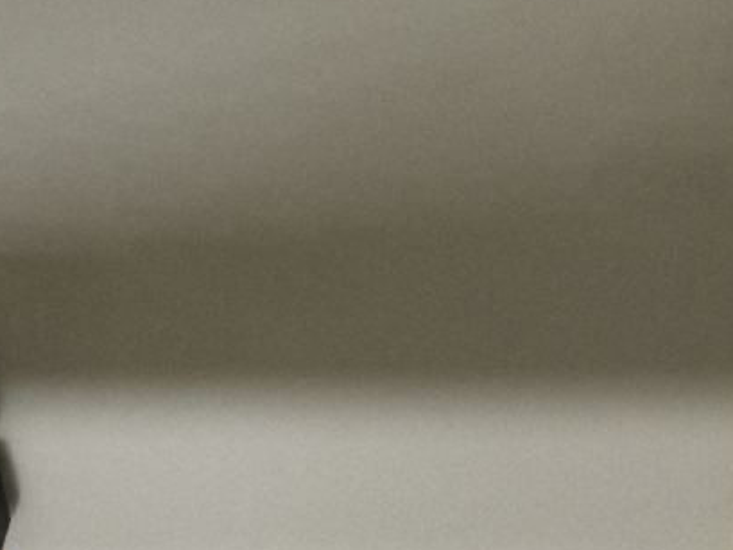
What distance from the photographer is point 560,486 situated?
0.350ft

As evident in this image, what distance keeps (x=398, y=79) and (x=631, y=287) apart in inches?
1.05

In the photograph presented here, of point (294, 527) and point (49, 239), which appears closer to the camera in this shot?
point (49, 239)

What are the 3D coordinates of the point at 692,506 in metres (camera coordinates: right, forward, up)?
(0.031, 0.109, -0.022)

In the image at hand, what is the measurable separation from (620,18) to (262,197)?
0.094 feet

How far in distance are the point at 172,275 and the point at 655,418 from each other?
44mm

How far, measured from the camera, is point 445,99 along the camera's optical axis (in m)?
0.083

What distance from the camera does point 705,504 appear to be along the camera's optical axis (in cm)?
10.9

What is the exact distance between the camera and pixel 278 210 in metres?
0.088

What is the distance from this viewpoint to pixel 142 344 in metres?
0.095

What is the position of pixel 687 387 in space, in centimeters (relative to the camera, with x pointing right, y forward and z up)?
(2.8, 10.0, -1.0)

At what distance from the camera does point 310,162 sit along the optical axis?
0.280 ft

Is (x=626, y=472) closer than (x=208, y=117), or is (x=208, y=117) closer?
(x=208, y=117)

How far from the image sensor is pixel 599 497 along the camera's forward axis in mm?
108

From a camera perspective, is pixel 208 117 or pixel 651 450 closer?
pixel 208 117

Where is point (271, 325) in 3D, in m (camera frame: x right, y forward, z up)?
(-0.008, 0.094, -0.004)

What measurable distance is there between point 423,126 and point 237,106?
1.4 cm

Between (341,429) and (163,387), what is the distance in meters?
0.016

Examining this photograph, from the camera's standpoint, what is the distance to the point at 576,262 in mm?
92

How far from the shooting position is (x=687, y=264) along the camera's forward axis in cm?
9.2

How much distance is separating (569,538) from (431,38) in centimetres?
5.4
